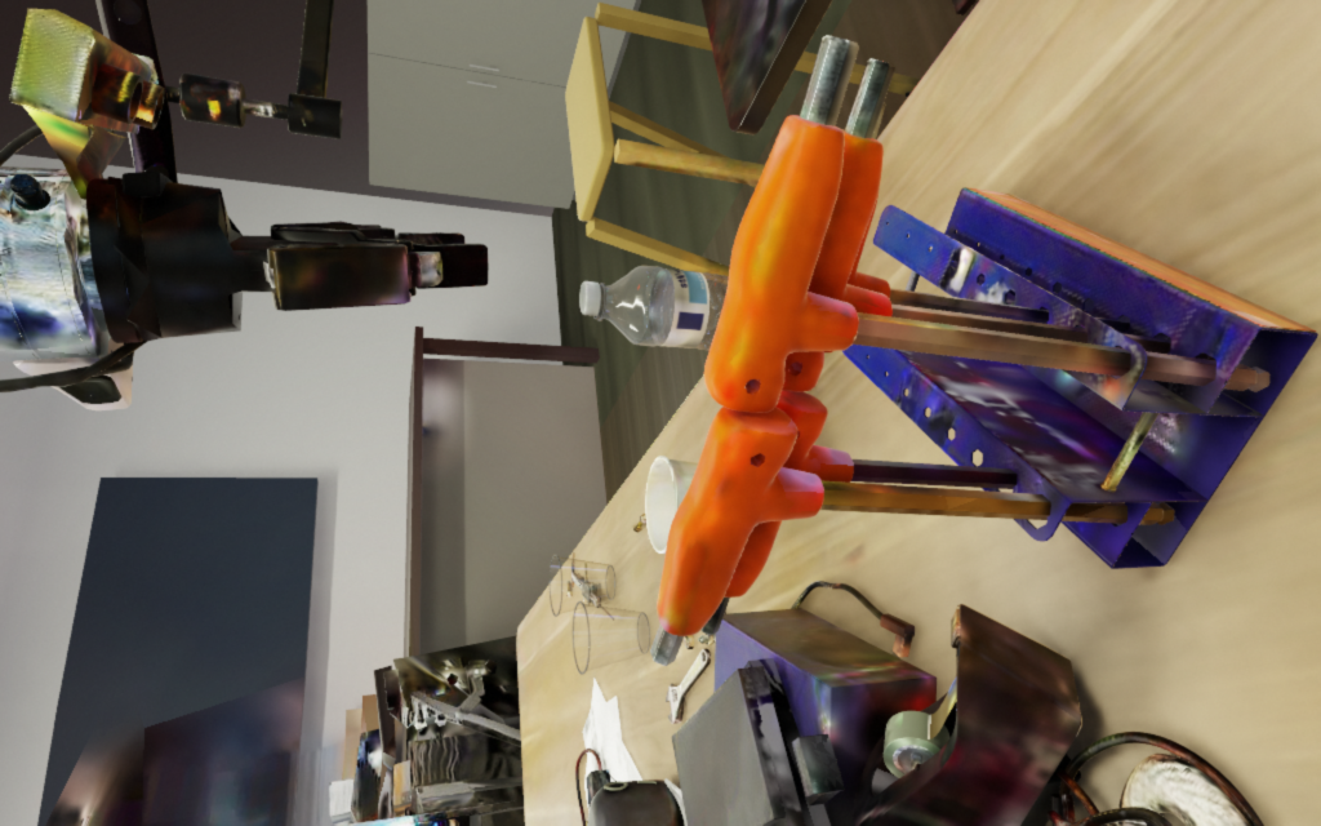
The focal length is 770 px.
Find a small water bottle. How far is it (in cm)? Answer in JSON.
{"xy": [662, 302], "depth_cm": 58.7}
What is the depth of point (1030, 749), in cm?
38.3
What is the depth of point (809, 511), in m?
0.27
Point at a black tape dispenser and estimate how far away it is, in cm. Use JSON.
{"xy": [1008, 720], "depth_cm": 38.2}
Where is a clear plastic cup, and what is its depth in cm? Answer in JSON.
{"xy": [569, 587], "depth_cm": 116.1}
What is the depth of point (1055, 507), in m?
0.32
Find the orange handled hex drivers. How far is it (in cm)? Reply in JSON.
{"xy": [792, 169], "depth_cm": 21.6}
